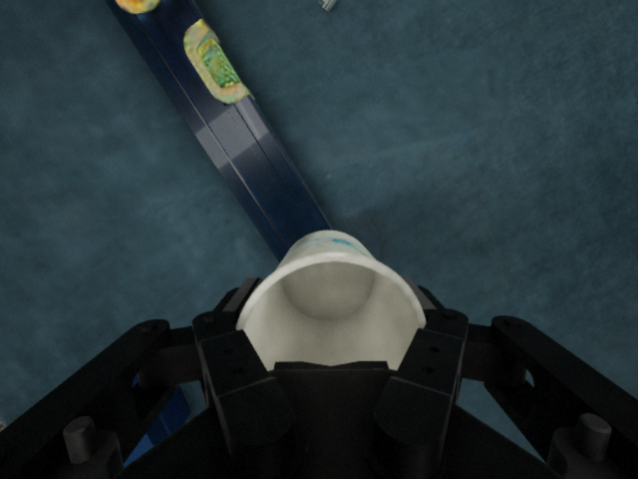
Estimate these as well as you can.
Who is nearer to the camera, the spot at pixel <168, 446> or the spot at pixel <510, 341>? The spot at pixel <168, 446>
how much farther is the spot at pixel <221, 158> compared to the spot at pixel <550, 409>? 14.6 centimetres
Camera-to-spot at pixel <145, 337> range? 9.6 centimetres
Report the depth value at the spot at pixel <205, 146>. 22.2 centimetres
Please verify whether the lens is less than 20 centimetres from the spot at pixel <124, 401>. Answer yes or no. Yes
